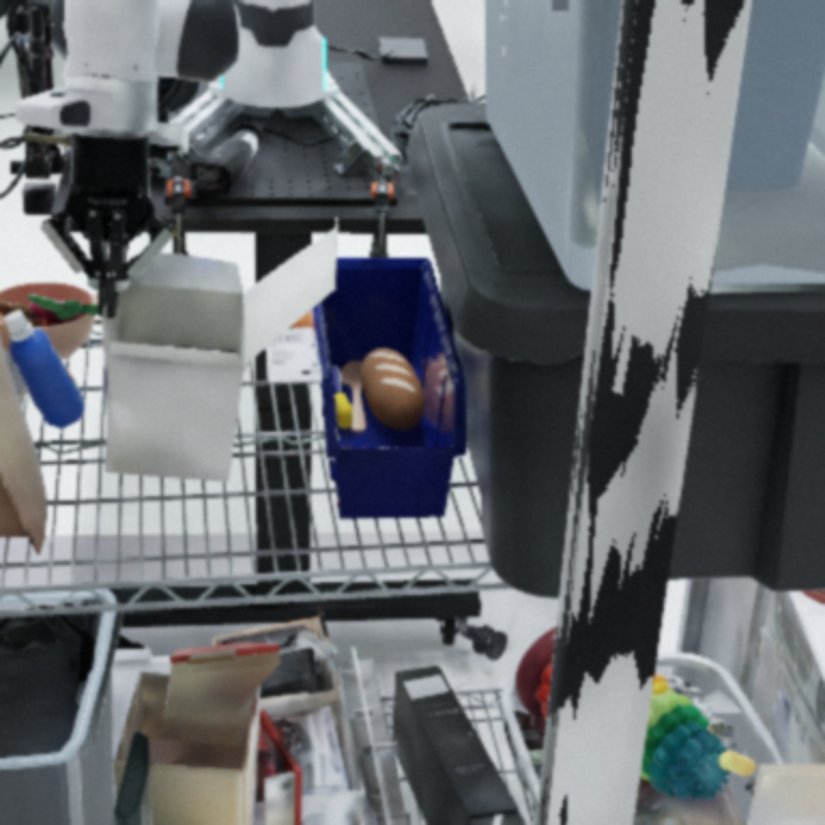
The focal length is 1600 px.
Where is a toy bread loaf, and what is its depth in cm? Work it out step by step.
Position in the image: (396, 400)
Edges: (367, 401), (416, 377)
Size in the image = sqrt((416 - 367)^2 + (401 - 377)^2) = 55 px
Actual size ≈ 5.6 cm
Distance from the camera = focal length * actual size / size in the image = 1600 * 5.6 / 55 = 162.9 cm
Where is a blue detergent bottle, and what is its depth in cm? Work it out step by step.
Position in the image: (48, 394)
Edges: (13, 311), (70, 425)
Size in the image = sqrt((70 - 13)^2 + (425 - 311)^2) = 127 px
Actual size ≈ 12.8 cm
Distance from the camera = focal length * actual size / size in the image = 1600 * 12.8 / 127 = 161.3 cm
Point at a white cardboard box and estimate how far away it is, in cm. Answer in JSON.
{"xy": [175, 304], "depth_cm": 161.4}
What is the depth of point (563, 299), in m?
1.262
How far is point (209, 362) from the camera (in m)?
1.486
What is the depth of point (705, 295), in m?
0.688
